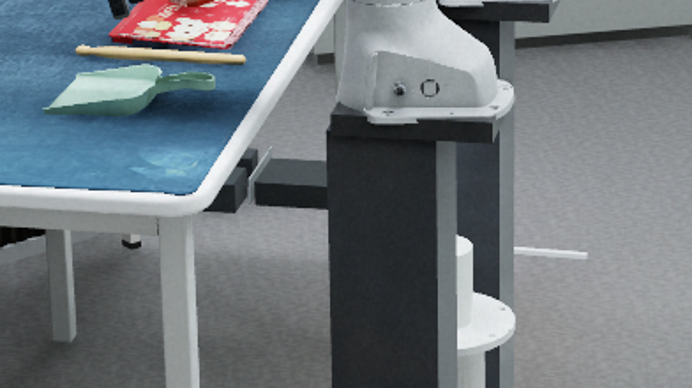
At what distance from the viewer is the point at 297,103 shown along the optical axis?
18.202 ft

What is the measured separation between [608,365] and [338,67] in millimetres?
671

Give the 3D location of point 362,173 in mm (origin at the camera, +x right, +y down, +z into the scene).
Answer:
(21, -25, 3268)

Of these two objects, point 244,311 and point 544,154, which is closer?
point 244,311

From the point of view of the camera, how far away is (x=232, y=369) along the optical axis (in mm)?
4305

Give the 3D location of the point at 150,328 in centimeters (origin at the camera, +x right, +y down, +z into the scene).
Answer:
(-33.3, 23.1, 446.4)

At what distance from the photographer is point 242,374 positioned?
4.285 m

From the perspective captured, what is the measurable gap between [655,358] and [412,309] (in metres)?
1.086

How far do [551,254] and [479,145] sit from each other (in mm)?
995

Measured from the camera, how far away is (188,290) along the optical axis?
10.270 ft

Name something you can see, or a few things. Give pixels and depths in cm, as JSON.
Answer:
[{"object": "light green dustpan", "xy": [97, 92], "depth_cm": 340.0}, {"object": "wooden stick", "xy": [207, 57], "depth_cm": 350.0}]

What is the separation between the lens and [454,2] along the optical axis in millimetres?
3667

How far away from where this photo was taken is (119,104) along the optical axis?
330.7 centimetres

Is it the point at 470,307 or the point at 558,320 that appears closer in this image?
the point at 470,307

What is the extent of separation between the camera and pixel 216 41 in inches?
140.80

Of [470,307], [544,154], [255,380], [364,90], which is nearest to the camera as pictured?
[364,90]

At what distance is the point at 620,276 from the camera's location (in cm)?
464.0

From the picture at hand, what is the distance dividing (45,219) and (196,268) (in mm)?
1571
